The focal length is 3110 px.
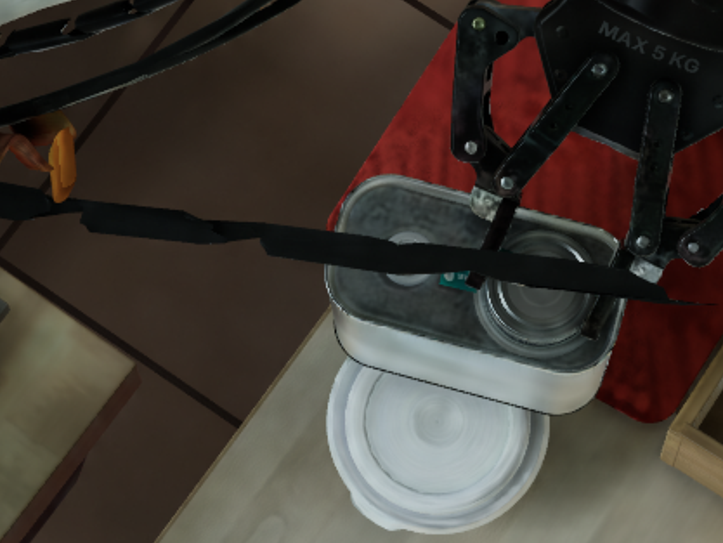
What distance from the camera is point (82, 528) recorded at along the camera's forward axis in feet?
7.621

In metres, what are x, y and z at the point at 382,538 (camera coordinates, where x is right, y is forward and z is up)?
(0.009, 1.393, -0.120)

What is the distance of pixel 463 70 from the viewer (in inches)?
45.76

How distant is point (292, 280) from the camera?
2.379 metres

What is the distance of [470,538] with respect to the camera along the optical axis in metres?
1.392

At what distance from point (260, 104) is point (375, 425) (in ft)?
3.656

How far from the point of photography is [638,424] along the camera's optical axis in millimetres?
1406

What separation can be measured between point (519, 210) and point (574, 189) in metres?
0.227

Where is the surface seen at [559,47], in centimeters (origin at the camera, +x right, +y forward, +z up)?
(7.3, 115.8, 8.3)

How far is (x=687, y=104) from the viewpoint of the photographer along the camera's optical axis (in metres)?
1.155

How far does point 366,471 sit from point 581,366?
15.6cm

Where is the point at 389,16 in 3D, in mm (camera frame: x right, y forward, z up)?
(22, 2444, 200)

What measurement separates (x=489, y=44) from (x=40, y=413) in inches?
15.73

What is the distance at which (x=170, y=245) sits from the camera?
7.843 ft

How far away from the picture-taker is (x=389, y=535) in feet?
4.572

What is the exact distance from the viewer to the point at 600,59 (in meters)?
1.149
